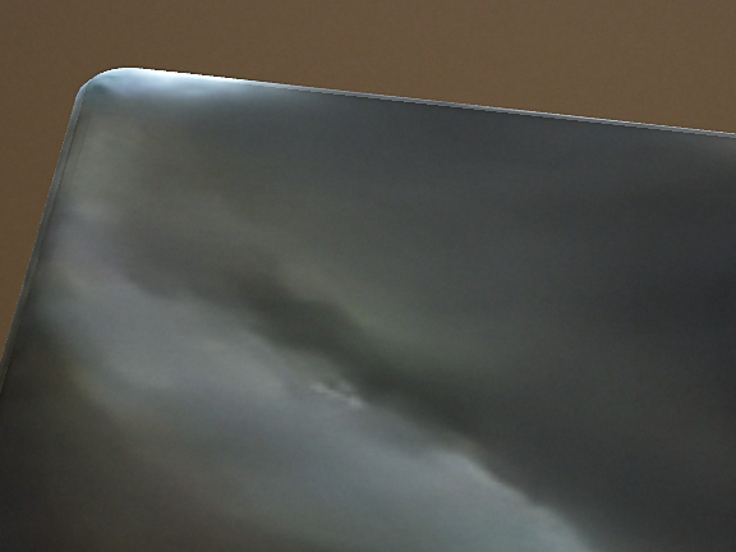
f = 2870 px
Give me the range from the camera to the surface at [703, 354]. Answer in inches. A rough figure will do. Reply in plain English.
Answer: The z-distance from the camera to the surface at [703, 354] is 43 inches.
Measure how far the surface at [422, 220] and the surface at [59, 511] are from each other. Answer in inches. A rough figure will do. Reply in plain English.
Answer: The distance separating the surface at [422, 220] and the surface at [59, 511] is roughly 9 inches.
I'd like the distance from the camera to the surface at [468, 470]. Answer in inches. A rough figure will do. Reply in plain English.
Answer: The surface at [468, 470] has a depth from the camera of 40 inches.
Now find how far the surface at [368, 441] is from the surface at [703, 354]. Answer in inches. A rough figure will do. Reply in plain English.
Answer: The surface at [703, 354] and the surface at [368, 441] are 6 inches apart.
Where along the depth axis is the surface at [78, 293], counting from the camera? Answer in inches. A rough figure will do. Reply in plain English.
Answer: In this image, the depth of the surface at [78, 293] is roughly 43 inches.
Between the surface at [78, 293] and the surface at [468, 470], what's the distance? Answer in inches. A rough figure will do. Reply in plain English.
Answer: Going straight from the surface at [78, 293] to the surface at [468, 470] covers 7 inches.
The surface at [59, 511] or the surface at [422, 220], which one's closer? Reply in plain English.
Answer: Weighing the surface at [422, 220] against the surface at [59, 511] for camera distance, the nearer is the surface at [59, 511].
